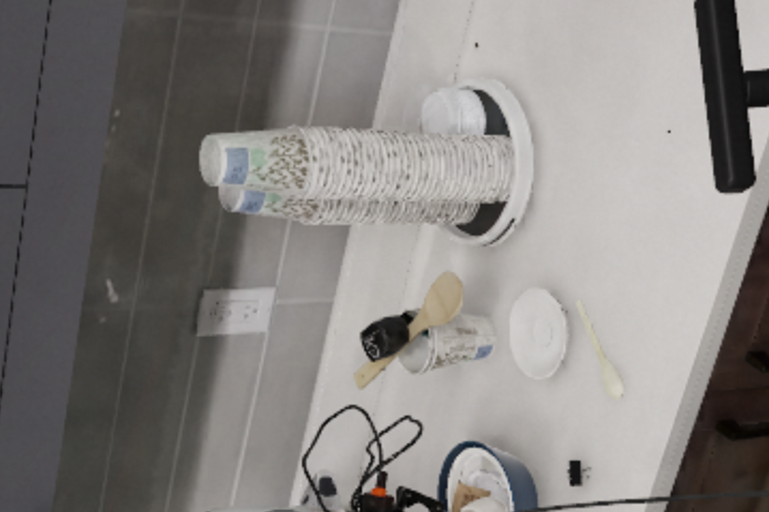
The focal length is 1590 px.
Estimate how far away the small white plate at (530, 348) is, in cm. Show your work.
True size ≈ 12.1 cm
Edges: (538, 287), (538, 378)
Size in pixels = 378 − 287 = 91 px
Depth = focal length × true size / size in pixels = 1590 × 12.1 / 91 = 211.4 cm
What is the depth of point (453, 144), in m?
2.05
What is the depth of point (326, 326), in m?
2.34
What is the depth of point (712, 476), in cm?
207.8
